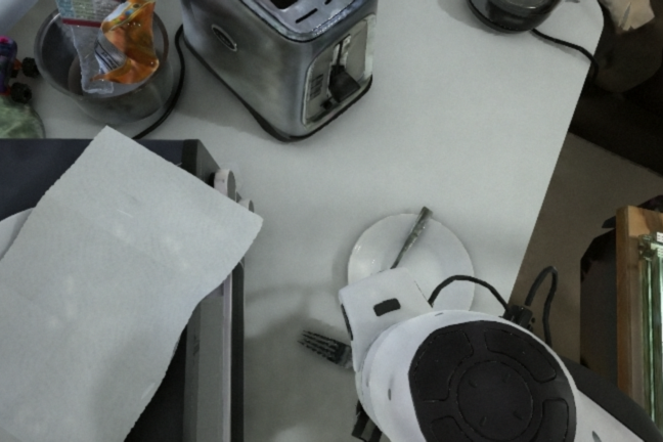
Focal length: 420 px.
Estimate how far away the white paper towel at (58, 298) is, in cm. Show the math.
Real size ~ 14.6 cm
Edges: (0, 261), (167, 369)
Size in pixels = sqrt((167 - 0)**2 + (369 - 261)**2) = 199 px
Distance = focal length * real size / size in pixels = 420 * 14.6 / 199 = 30.8 cm
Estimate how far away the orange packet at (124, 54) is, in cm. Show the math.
Real size ~ 8.6 cm
Edges: (124, 3), (124, 83)
Size in pixels = 83 - 3 = 80 px
Distance = focal length * real size / size in pixels = 420 * 8.6 / 80 = 45.1 cm
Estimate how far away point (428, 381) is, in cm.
18.7
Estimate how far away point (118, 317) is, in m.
0.303
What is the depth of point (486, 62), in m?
0.682
